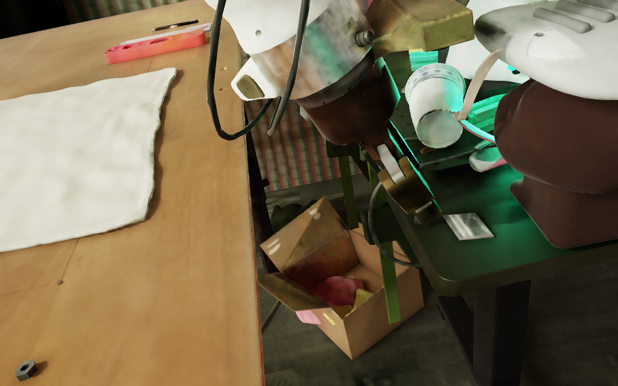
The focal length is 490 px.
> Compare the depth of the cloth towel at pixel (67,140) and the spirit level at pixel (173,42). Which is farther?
the spirit level
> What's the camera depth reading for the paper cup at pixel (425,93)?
approx. 0.549 m
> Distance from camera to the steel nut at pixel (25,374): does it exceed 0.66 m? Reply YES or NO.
NO
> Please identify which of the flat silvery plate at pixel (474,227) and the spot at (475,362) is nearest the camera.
the flat silvery plate at pixel (474,227)
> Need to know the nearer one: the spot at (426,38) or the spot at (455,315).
the spot at (426,38)
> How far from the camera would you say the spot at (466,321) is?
approx. 1.177 m
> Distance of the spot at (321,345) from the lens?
approx. 1.329 m
